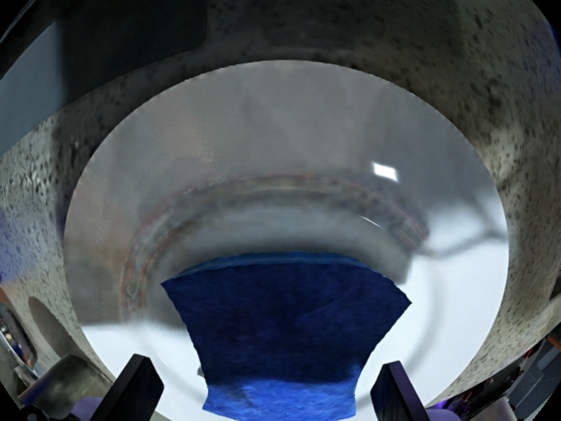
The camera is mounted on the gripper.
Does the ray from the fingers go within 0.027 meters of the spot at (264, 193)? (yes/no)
no
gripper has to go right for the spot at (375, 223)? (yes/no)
yes
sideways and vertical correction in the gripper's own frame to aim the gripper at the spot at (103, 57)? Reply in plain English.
Move the gripper 0.078 meters left and 0.135 meters up.
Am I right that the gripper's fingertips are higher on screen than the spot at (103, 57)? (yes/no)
No.
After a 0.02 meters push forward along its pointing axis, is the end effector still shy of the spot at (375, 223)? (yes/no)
no
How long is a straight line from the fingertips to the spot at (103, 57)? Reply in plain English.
The spot at (103, 57) is 0.157 meters away.
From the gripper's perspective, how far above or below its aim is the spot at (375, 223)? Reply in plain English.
Shift 0.057 meters up to line up.
